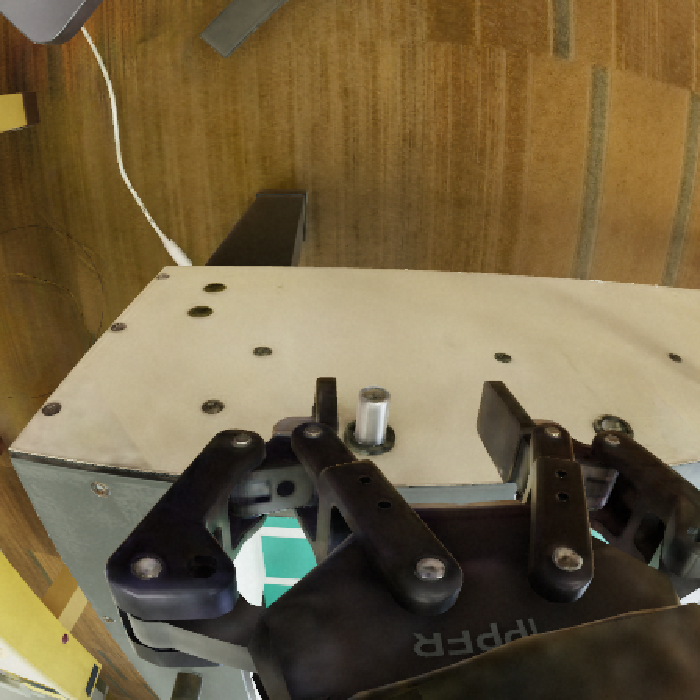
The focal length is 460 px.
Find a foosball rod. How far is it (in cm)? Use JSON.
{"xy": [372, 400], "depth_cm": 21.5}
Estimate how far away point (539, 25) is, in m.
0.756
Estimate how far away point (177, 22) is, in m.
0.817
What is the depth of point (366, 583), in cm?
7.1
